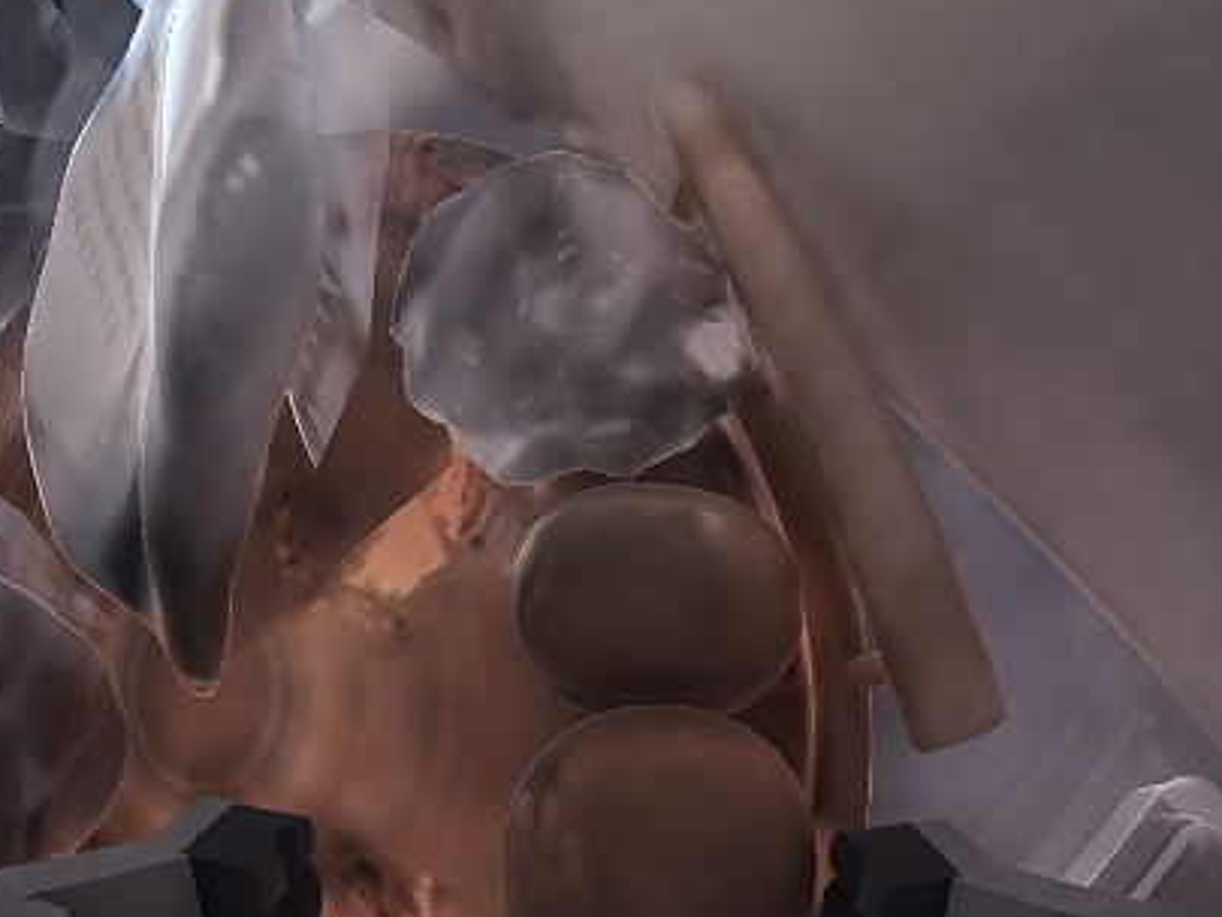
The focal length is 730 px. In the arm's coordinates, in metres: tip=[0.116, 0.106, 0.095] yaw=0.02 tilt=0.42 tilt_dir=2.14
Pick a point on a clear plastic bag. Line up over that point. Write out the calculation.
Clear plastic bag: pixel (10, 206)
Going straight down, the gripper lands at: (624, 839)
Gap right in the picture ≈ -0.108 m
Gap up in the picture ≈ 0.101 m
Picture right, in the arm's axes = (cos(yaw), sin(yaw)) = (cos(0.02), sin(0.02)) = (1.000, 0.020)
Picture up, in the arm's axes = (-sin(yaw), cos(yaw)) = (-0.020, 1.000)
Move = gap right × picture right + gap up × picture up = -0.108 × (1.000, 0.020) + 0.101 × (-0.020, 1.000) = (-0.110, 0.099) m
Target = tip + move = (0.116, 0.106) + (-0.110, 0.099) = (0.006, 0.205) m
Distance to move = √((-0.110)² + 0.099²) = 0.148 m
Lined up before moving (within 0.02 m)? 0.148 ≥ 0.02, so no
